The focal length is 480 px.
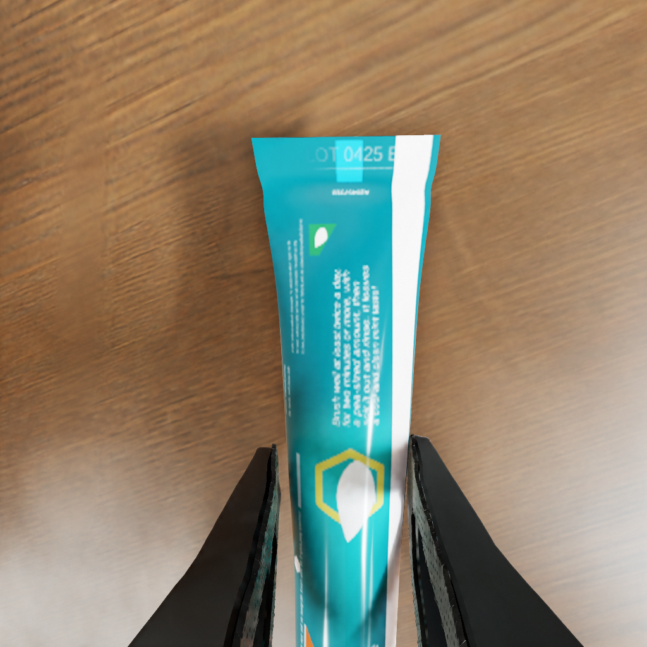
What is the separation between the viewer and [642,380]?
12.6 centimetres

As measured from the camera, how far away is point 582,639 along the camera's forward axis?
13.7cm

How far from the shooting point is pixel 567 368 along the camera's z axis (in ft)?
0.420

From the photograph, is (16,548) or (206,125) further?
(16,548)

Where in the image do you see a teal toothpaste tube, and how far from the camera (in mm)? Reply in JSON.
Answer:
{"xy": [345, 236], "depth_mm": 91}

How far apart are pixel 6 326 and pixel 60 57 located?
79mm

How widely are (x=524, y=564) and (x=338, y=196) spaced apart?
0.117m

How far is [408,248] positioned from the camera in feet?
0.305

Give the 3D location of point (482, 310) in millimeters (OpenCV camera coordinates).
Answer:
(43, -4, 129)

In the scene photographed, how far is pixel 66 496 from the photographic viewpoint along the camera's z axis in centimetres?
14.9

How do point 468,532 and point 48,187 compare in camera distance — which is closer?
point 468,532

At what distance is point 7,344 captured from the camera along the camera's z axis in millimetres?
144

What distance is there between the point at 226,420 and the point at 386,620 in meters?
0.068

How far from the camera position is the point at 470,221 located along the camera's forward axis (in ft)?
0.413

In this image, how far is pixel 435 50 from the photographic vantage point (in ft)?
0.399

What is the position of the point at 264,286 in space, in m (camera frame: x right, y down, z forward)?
(-0.017, -0.010, 0.134)

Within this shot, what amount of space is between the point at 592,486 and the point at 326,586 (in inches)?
3.29

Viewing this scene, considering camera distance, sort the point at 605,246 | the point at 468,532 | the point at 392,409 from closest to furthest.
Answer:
the point at 468,532
the point at 392,409
the point at 605,246
